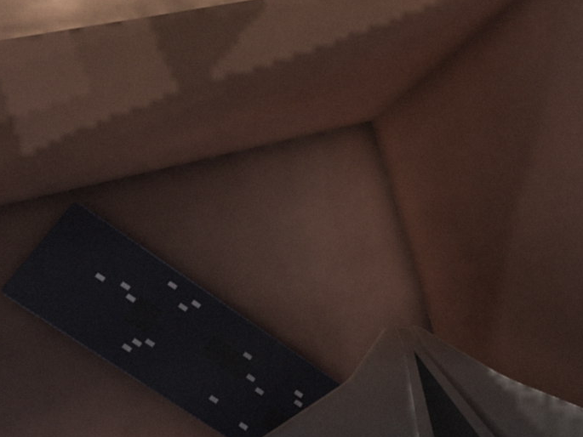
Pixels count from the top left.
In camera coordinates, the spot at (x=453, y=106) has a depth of 9.7 centimeters.
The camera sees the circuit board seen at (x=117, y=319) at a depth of 11.7 centimeters.
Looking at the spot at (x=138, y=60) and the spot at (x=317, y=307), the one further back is the spot at (x=317, y=307).
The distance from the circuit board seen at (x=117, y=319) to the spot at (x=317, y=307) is 3.7 centimeters.
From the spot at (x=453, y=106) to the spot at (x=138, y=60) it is 5.3 centimeters.
